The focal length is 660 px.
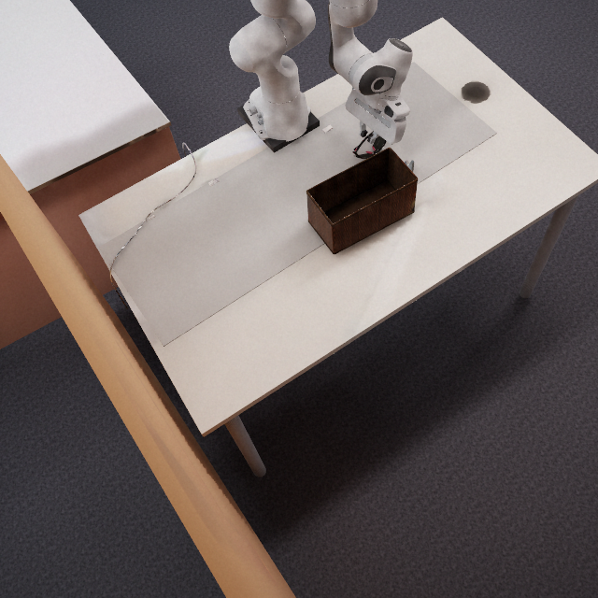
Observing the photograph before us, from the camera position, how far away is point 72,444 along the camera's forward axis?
2.387 m

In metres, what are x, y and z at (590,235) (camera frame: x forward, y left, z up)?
(2.619, -1.154, 0.249)

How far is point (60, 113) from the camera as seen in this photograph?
2168mm

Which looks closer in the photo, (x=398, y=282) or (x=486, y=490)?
(x=398, y=282)

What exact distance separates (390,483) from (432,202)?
968 millimetres

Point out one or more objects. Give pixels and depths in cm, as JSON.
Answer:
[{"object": "dark brown wooden bin", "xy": [349, 206], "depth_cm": 187.9}]

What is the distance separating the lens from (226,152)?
2.018 metres

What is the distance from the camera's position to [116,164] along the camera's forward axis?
217.5 centimetres

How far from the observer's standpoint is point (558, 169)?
6.205ft

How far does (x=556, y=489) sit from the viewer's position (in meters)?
2.182

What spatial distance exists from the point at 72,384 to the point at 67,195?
0.744 meters

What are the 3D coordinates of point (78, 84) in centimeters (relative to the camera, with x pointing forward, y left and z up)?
(222.4, 73.9, 72.0)

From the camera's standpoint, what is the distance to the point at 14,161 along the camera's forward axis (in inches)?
82.16

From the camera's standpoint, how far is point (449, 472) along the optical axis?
7.333ft

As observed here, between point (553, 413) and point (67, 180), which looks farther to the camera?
point (553, 413)

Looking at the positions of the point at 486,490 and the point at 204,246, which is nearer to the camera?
the point at 204,246

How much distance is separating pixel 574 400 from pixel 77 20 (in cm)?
222.1

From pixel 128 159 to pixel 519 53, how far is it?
1971 millimetres
